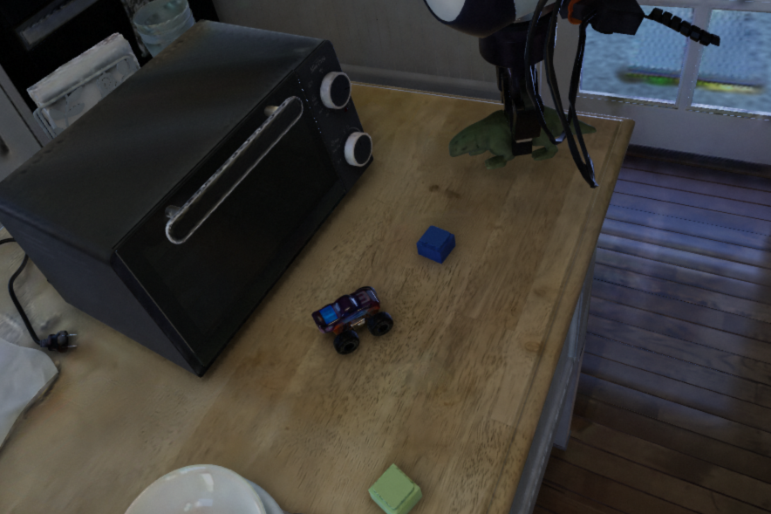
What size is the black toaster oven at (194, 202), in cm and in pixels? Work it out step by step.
Actual size ~ 40.7 cm
Edge pixels: (70, 304), (348, 77)
Size in the image = sqrt((348 - 70)**2 + (304 - 77)**2) = 359 px
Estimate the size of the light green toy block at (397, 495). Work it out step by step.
Actual size ~ 3.8 cm
Edge pixels: (379, 478), (412, 508)
Size in the image = sqrt((412 - 379)**2 + (508 - 478)**2) = 45 px
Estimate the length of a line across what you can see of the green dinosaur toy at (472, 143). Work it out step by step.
Actual size ~ 7.1 cm
Edge pixels: (448, 147), (510, 137)
Size in the image = sqrt((510 - 448)**2 + (147 - 137)**2) = 63 px
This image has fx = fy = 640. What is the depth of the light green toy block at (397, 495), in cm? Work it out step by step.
Distance from the camera = focal length * actual size / size in the image = 640 * 3.8 / 45 = 54.0 cm
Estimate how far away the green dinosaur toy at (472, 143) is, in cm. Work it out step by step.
Distance from the camera = focal length * actual size / size in the image = 640 * 7.1 / 63 = 72.1 cm
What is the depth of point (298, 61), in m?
0.714
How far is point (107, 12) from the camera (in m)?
1.998
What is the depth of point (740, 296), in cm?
161.2
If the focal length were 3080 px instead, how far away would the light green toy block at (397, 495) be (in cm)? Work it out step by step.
Distance from the camera = focal length * actual size / size in the image = 3080 * 3.8 / 45 = 260.1 cm
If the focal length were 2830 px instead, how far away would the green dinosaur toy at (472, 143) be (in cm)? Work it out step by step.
Distance from the camera = focal length * actual size / size in the image = 2830 * 7.1 / 63 = 318.9 cm
